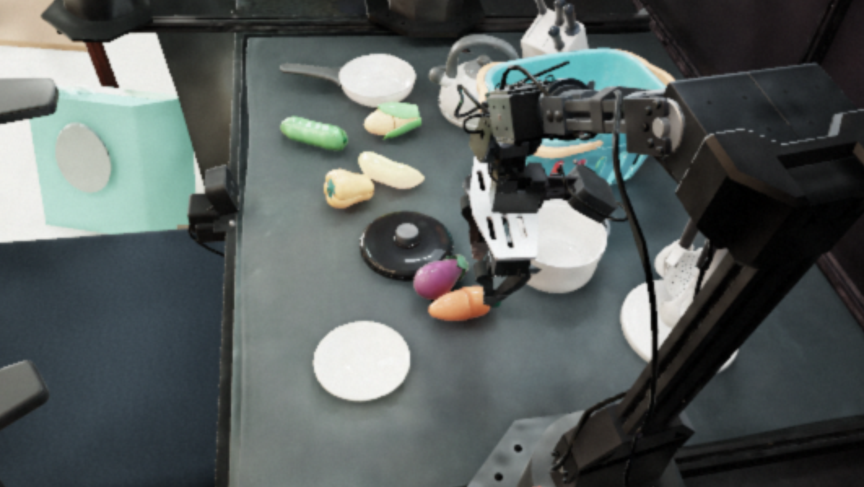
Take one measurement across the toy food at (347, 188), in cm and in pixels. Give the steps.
Real span ≈ 6.3 cm
Edges: (323, 188), (374, 188)
Span in the image = 374 − 323 = 51 px
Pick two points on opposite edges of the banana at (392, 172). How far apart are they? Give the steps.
Real span ≈ 8.9 cm
Edges: (358, 160), (419, 183)
Span in the image = √((419 − 358)² + (183 − 160)²) = 65 px
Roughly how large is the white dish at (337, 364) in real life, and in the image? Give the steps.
Real span ≈ 9.8 cm
Edges: (314, 360), (410, 360)
Span in the image = 410 − 314 = 96 px
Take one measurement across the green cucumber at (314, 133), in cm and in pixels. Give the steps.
Real span ≈ 9.4 cm
Edges: (281, 125), (348, 142)
Span in the image = √((348 − 281)² + (142 − 125)²) = 69 px
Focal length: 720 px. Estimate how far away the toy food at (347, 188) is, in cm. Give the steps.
Depth = focal length × real span / span in the image = 720 × 6.3 / 51 = 88.9 cm
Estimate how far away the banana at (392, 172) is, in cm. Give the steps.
Depth = focal length × real span / span in the image = 720 × 8.9 / 65 = 98.6 cm
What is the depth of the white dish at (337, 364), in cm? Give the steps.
Depth = focal length × real span / span in the image = 720 × 9.8 / 96 = 73.5 cm
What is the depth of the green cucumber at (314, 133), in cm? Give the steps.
Depth = focal length × real span / span in the image = 720 × 9.4 / 69 = 98.1 cm
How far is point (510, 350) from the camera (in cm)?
79.6
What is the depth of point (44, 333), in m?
1.074
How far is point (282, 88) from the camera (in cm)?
109.2
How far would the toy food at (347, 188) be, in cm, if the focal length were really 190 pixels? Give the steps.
Depth = focal length × real span / span in the image = 190 × 6.3 / 51 = 23.5 cm
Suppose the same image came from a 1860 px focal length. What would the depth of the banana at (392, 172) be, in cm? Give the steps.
Depth = focal length × real span / span in the image = 1860 × 8.9 / 65 = 254.7 cm
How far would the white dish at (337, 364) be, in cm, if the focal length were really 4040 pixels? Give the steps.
Depth = focal length × real span / span in the image = 4040 × 9.8 / 96 = 412.4 cm
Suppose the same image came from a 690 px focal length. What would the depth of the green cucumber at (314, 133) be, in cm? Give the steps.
Depth = focal length × real span / span in the image = 690 × 9.4 / 69 = 94.0 cm
